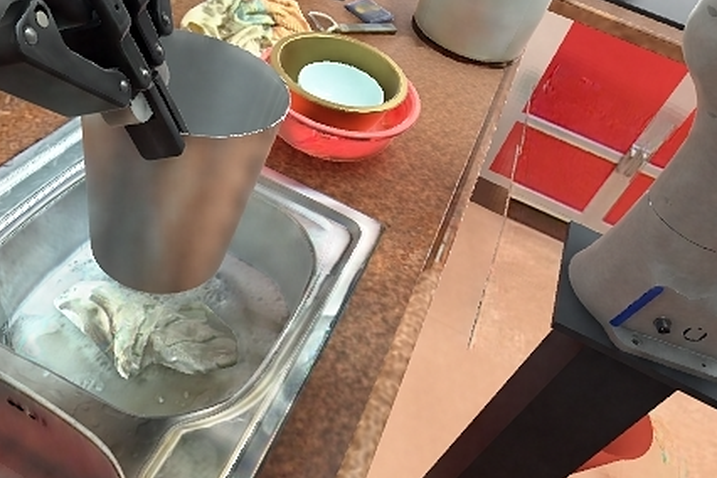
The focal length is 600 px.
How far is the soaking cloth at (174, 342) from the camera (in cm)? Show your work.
True size: about 21.1 cm
Opposite edges: (67, 317), (238, 358)
Size in pixels = sqrt((238 - 67)^2 + (358 - 317)^2) = 176 px
Distance = focal length * true size / size in pixels = 600 * 21.1 / 176 = 71.9 cm
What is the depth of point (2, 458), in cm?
63.5
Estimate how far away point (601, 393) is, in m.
0.773
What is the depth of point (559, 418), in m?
0.830
